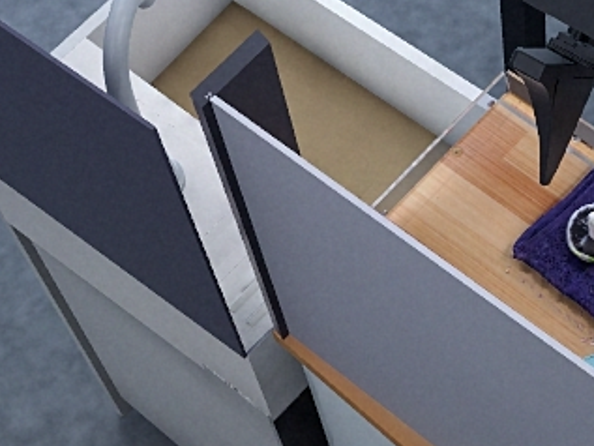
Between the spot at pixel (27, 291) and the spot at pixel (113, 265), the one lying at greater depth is the spot at pixel (27, 291).
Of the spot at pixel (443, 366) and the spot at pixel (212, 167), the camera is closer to the spot at pixel (443, 366).
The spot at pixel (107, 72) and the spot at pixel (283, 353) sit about 0.8 ft from each other.
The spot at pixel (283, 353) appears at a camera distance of 4.2 ft.
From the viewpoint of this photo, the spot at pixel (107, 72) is 3.9 ft away.
